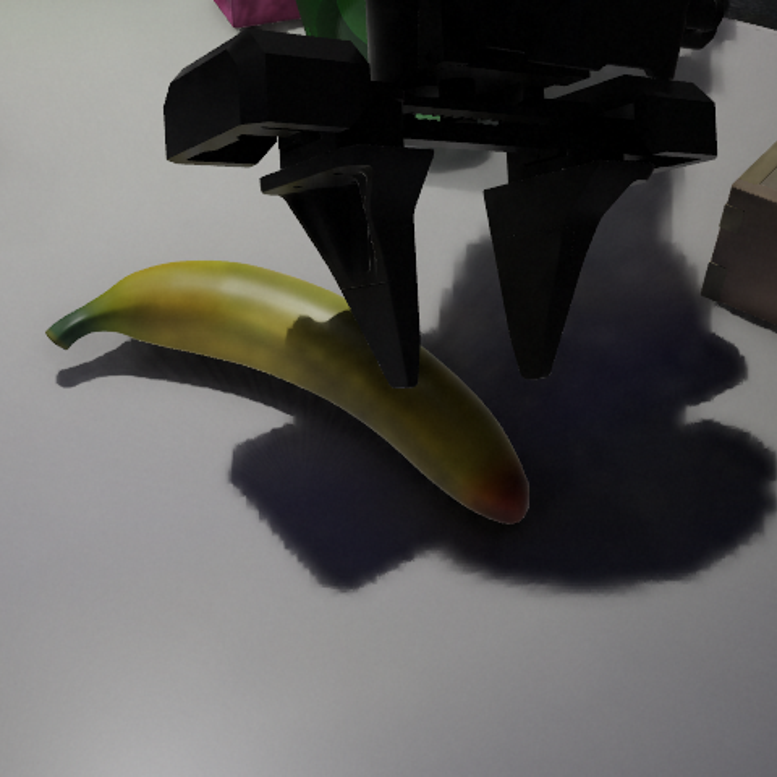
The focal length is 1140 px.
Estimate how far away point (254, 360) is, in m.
0.410
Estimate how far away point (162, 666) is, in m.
0.331
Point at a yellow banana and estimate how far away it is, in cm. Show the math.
Position in the image: (190, 298)
Endpoints: (113, 286), (513, 446)
Size in the image = √((513 − 113)² + (446 − 286)²) = 431 px
Real size ≈ 15.7 cm
Distance from the camera = focal length × real size ÷ size in the image = 1140 × 15.7 ÷ 431 = 41.5 cm
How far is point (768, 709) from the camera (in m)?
0.322
